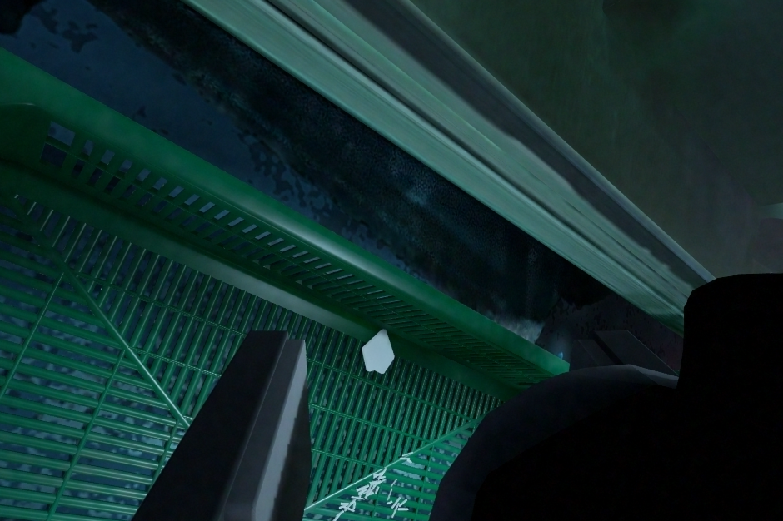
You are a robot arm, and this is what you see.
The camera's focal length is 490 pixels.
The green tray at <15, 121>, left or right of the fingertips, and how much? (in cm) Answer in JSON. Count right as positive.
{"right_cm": -14}
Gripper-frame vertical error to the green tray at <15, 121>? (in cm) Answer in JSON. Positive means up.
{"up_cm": 4}
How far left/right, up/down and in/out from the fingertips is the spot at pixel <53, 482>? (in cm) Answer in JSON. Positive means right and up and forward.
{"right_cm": -15, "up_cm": -10, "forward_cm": 9}
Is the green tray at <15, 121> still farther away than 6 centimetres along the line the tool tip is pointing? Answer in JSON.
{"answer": true}
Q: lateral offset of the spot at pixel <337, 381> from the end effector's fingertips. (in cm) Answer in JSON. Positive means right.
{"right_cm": -3}
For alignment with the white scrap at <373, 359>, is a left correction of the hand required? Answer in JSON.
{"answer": true}
